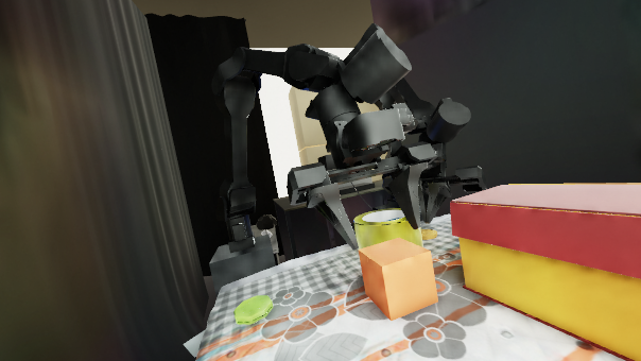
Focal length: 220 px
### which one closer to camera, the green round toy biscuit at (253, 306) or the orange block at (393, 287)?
orange block

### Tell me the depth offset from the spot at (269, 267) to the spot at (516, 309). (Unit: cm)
-34.7

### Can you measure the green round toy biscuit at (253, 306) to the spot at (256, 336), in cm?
4.3

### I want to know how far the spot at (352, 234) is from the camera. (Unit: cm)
23.9

